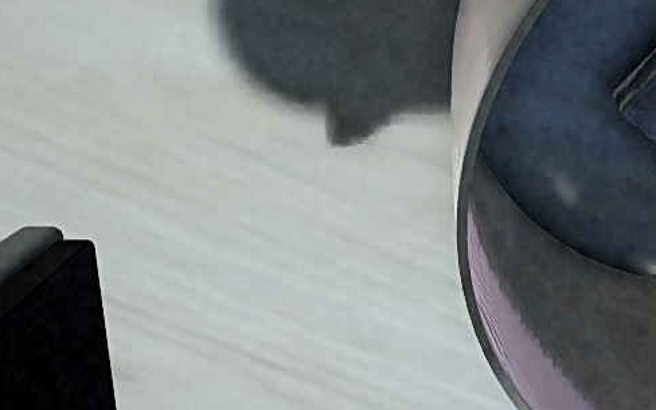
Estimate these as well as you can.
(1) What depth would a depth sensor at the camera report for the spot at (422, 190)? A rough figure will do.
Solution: Approx. 16 centimetres
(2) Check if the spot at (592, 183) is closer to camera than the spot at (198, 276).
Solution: Yes
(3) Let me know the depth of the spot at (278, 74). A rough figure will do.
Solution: Approx. 15 centimetres
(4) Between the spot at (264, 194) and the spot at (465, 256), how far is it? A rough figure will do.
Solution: Approx. 8 centimetres
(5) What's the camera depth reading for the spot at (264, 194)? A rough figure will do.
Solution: Approx. 17 centimetres
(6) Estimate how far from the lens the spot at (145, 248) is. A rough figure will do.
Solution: Approx. 18 centimetres
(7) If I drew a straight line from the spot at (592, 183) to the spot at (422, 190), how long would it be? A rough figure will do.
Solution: Approx. 4 centimetres
